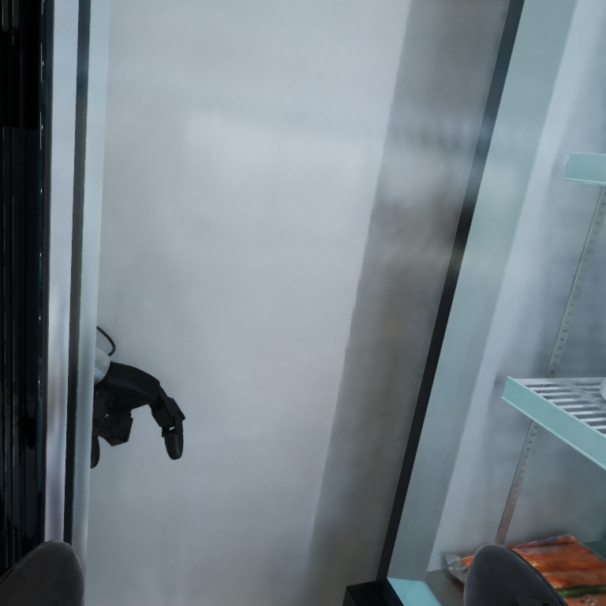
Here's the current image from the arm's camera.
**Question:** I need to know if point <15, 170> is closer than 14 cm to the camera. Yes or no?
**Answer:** no

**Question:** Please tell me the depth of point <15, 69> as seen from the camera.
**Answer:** Estimated at 27.8 cm.

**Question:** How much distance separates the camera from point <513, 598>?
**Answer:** Depth: 11.4 cm.

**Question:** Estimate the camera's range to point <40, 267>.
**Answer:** That's 30.3 cm.

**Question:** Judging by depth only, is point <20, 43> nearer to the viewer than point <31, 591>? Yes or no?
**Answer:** no

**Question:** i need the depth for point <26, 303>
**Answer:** Maybe 31.2 cm.

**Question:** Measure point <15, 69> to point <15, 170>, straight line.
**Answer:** That's roughly 5.3 cm.

